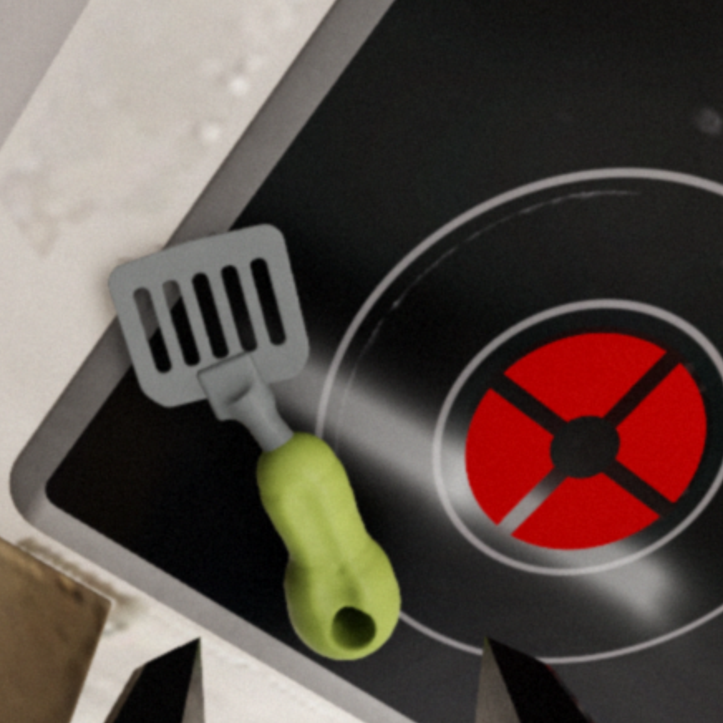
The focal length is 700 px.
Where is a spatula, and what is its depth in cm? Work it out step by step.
Position in the image: (359, 576)
Edge pixels: (188, 240), (325, 656)
Size in the image = √((325 − 188)² + (656 − 240)²) = 438 px
True size ≈ 8.3 cm
Depth = focal length × true size / size in the image = 700 × 8.3 / 438 = 13.3 cm
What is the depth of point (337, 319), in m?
0.136
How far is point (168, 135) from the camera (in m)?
0.125
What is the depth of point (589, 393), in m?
0.141
